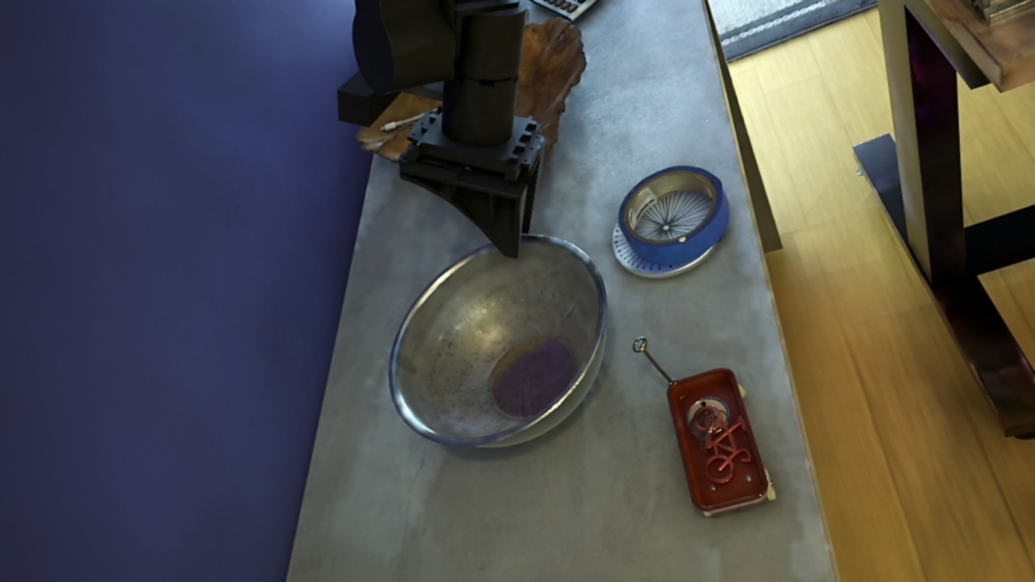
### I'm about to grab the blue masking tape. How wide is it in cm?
9.2 cm

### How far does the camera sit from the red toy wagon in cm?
50.5 cm

